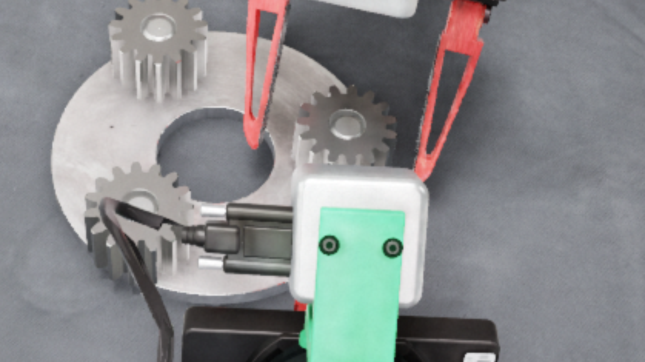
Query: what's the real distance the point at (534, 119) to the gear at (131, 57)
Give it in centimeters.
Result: 18.2 centimeters
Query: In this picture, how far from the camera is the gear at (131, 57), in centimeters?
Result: 56.2 centimeters
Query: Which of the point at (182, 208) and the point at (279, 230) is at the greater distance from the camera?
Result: the point at (182, 208)
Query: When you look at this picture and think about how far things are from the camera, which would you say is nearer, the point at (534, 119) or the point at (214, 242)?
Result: the point at (214, 242)
